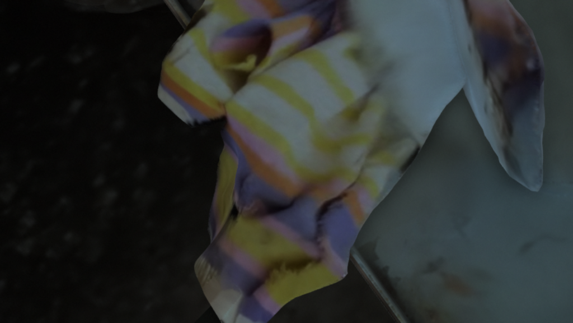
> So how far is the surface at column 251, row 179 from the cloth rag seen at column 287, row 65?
Around 6.4 centimeters.
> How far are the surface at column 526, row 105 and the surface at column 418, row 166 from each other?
Around 7.8 centimeters.
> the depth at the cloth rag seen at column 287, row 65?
Around 107.2 centimeters.
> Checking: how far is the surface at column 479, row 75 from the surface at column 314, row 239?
Around 12.3 centimeters.
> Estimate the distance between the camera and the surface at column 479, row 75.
Around 105.8 centimeters.
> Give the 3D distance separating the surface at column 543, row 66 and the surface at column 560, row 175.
Around 7.2 centimeters.
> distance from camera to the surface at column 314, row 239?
Around 105.0 centimeters.
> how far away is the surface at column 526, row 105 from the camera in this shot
Around 103.1 centimeters.
